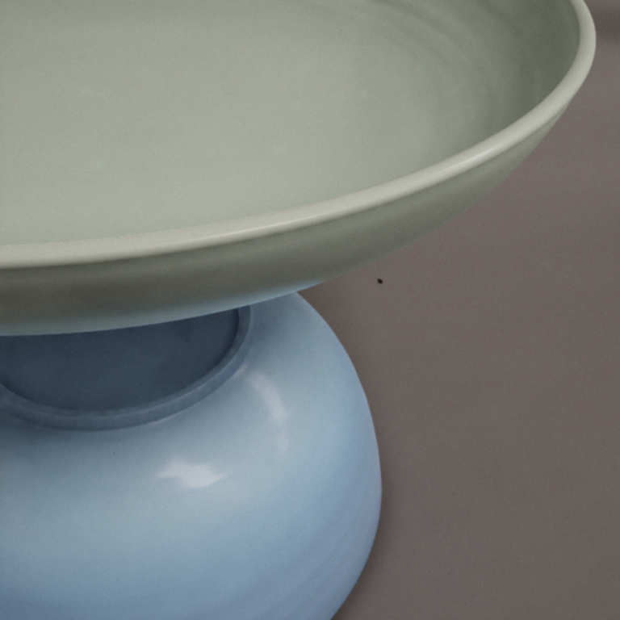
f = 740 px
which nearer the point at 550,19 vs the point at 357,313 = The point at 550,19
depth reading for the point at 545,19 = 15.8 centimeters
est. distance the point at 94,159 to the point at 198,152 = 2.0 centimeters
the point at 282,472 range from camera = 15.6 centimeters
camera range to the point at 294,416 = 16.3 centimeters
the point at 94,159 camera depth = 14.1 centimeters
